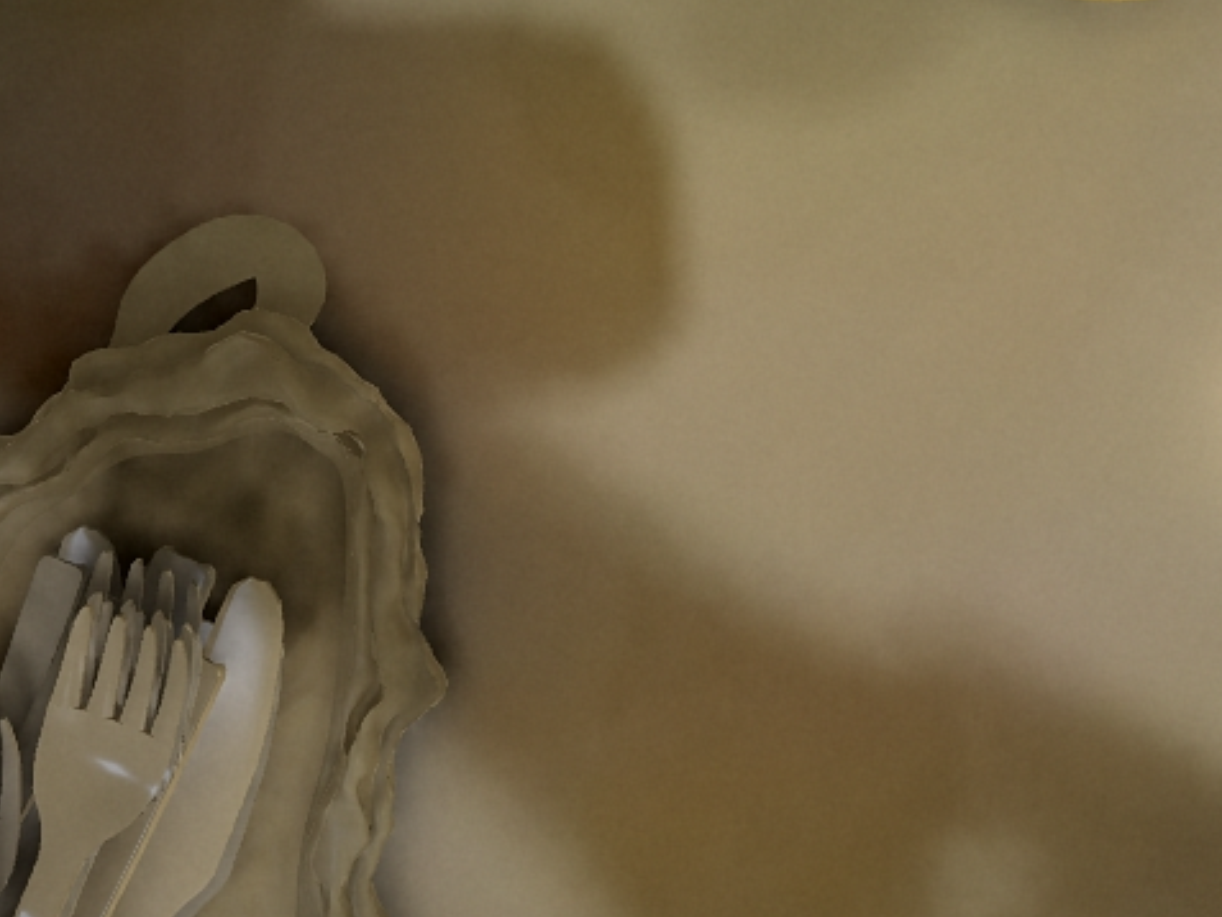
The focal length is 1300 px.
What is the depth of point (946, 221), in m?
0.250
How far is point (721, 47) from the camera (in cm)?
24.7
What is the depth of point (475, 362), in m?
0.261
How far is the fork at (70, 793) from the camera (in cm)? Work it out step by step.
Physical span ≈ 2.1 cm
Edge pixels: (33, 784), (141, 811)
Apparent span = √((141 - 33)² + (811 - 784)²) = 111 px
Depth = focal length × physical span / apparent span = 1300 × 2.1 / 111 = 24.6 cm
